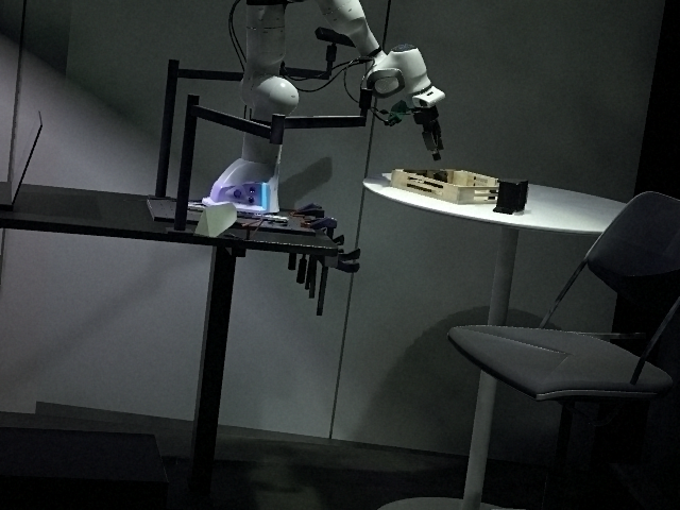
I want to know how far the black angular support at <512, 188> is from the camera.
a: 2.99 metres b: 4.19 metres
b
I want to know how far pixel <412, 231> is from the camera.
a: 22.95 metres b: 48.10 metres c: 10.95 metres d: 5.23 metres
d
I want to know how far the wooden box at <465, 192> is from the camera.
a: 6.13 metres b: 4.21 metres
b
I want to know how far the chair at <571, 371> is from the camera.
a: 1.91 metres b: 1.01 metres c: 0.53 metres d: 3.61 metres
d
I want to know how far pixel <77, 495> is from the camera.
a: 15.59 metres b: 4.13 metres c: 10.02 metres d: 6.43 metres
b
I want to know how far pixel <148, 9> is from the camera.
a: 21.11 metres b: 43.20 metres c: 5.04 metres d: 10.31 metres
c
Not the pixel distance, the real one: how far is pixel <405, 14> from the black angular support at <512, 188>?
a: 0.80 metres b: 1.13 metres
b
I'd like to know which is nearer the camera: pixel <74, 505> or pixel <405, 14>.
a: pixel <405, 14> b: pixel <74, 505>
b
